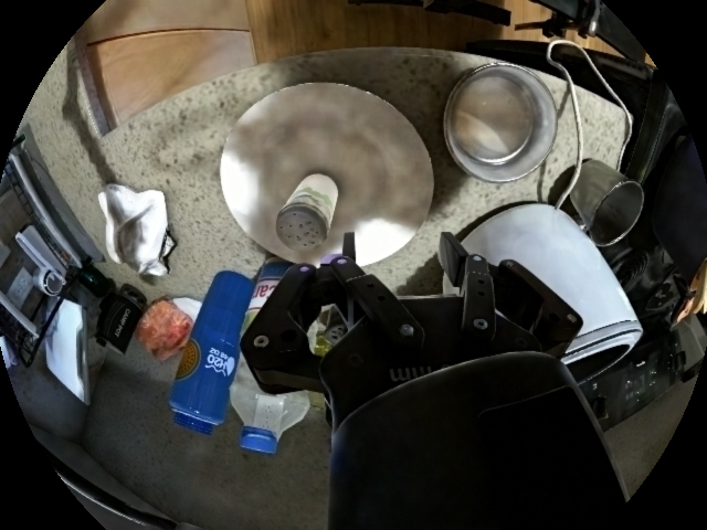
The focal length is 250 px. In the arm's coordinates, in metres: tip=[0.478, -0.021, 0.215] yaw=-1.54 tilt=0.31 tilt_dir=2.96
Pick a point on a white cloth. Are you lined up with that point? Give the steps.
White cloth: pixel (145, 251)
Going straight down, the gripper lands at: (387, 167)
Error right in the image ~ -0.378 m
Error up in the image ~ -0.090 m
Image right, in the arm's axes = (cos(yaw), sin(yaw)) = (cos(-1.54), sin(-1.54)) = (0.031, -1.000)
Image up, in the arm's axes = (-sin(yaw), cos(yaw)) = (1.000, 0.031)
Move = error right * image right + error up * image up = -0.378 * (0.031, -1.000) + (-0.090) * (1.000, 0.031) = (-0.102, 0.375) m
New position = tip + move = (0.478, -0.021) + (-0.102, 0.375) = (0.376, 0.354) m
Length of the move = sqrt((-0.102)**2 + 0.375**2) = 0.389 m
Lined up (within 0.02 m)? 0.389 >= 0.02, so no
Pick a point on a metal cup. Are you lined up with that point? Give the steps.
Metal cup: pixel (600, 203)
Going straight down, the gripper lands at: (387, 167)
Error right in the image ~ 0.239 m
Error up in the image ~ 0.029 m (as if seen from straight overhead; perspective puts the point's pixel below the landing spot)
Image right, in the arm's axes = (cos(yaw), sin(yaw)) = (cos(-1.54), sin(-1.54)) = (0.031, -1.000)
Image up, in the arm's axes = (-sin(yaw), cos(yaw)) = (1.000, 0.031)
Move = error right * image right + error up * image up = 0.239 * (0.031, -1.000) + 0.029 * (1.000, 0.031) = (0.036, -0.238) m
New position = tip + move = (0.478, -0.021) + (0.036, -0.238) = (0.514, -0.259) m
Length of the move = sqrt(0.036**2 + (-0.238)**2) = 0.241 m
Lined up (within 0.02 m)? 0.241 >= 0.02, so no
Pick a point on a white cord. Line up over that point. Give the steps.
White cord: pixel (578, 122)
Going straight down, the gripper lands at: (387, 167)
Error right in the image ~ 0.201 m
Error up in the image ~ 0.099 m
Image right, in the arm's axes = (cos(yaw), sin(yaw)) = (cos(-1.54), sin(-1.54)) = (0.031, -1.000)
Image up, in the arm's axes = (-sin(yaw), cos(yaw)) = (1.000, 0.031)
Move = error right * image right + error up * image up = 0.201 * (0.031, -1.000) + 0.099 * (1.000, 0.031) = (0.105, -0.198) m
New position = tip + move = (0.478, -0.021) + (0.105, -0.198) = (0.583, -0.219) m
Length of the move = sqrt(0.105**2 + (-0.198)**2) = 0.224 m
Lined up before moving (within 0.02 m)? 0.224 >= 0.02, so no
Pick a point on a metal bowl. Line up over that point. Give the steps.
Metal bowl: pixel (507, 102)
Going straight down, the gripper lands at: (387, 167)
Error right in the image ~ 0.125 m
Error up in the image ~ 0.089 m
Image right, in the arm's axes = (cos(yaw), sin(yaw)) = (cos(-1.54), sin(-1.54)) = (0.031, -1.000)
Image up, in the arm's axes = (-sin(yaw), cos(yaw)) = (1.000, 0.031)
Move = error right * image right + error up * image up = 0.125 * (0.031, -1.000) + 0.089 * (1.000, 0.031) = (0.093, -0.122) m
New position = tip + move = (0.478, -0.021) + (0.093, -0.122) = (0.571, -0.143) m
Length of the move = sqrt(0.093**2 + (-0.122)**2) = 0.153 m
Lined up before moving (within 0.02 m)? 0.153 >= 0.02, so no
